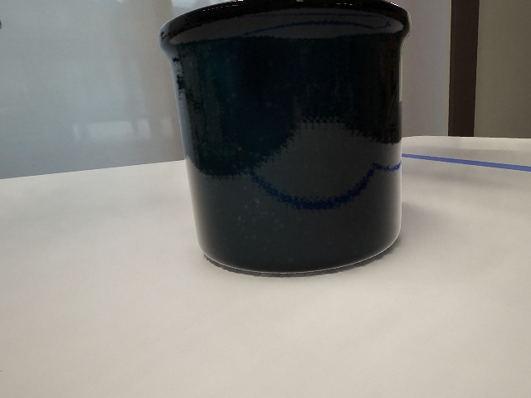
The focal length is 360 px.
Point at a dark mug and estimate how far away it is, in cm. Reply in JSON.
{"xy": [331, 163], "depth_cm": 12.1}
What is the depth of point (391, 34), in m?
0.125
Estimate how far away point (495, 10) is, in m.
1.676
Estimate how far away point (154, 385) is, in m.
0.081
